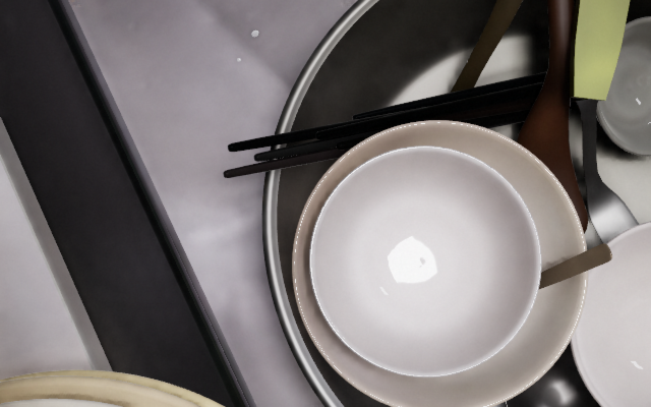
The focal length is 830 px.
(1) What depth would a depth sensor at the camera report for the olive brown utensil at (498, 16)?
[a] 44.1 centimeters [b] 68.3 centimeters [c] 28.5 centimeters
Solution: [a]
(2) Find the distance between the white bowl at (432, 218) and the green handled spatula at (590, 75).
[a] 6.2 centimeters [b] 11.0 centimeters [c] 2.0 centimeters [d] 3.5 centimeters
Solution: [b]
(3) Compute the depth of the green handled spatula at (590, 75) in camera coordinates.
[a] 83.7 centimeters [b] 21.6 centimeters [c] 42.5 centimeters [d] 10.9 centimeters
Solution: [c]
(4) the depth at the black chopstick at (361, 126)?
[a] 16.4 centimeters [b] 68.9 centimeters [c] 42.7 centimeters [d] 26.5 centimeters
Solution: [c]
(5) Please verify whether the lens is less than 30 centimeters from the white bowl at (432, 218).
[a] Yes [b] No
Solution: [b]
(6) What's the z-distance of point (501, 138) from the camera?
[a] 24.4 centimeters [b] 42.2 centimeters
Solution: [b]
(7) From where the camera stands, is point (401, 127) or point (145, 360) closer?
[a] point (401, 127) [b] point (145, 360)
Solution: [b]
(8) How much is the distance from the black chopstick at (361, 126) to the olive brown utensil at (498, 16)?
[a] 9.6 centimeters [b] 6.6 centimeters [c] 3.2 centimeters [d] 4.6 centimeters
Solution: [a]
